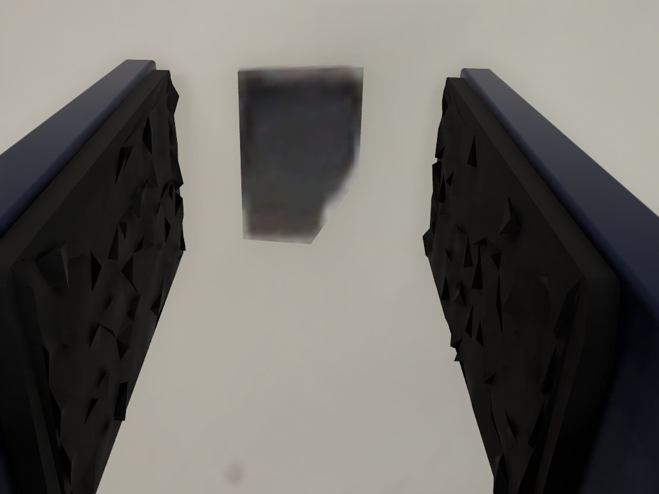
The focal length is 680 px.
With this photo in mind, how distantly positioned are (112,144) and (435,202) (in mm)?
44

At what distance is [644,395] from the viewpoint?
3.7 centimetres

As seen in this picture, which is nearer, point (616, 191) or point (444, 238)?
point (616, 191)

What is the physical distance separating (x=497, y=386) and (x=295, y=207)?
4.5 cm

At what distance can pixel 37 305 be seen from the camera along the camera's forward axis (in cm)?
4.2

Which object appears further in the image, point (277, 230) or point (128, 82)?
point (277, 230)

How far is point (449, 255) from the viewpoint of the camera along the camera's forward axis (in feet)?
0.260

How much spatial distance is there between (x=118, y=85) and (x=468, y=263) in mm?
41

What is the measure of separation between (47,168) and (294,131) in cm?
4.3

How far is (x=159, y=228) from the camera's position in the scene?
0.256ft

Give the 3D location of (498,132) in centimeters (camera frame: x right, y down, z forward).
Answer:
(1.6, -1.1, 6.5)

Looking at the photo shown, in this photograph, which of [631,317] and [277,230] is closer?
[631,317]

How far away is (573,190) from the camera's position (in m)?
0.051

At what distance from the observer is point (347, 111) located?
0.089 metres

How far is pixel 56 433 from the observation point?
4.7 centimetres

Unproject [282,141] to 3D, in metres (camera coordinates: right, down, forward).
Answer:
(-0.006, -0.014, 0.091)

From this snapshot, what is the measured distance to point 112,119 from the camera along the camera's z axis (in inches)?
2.55
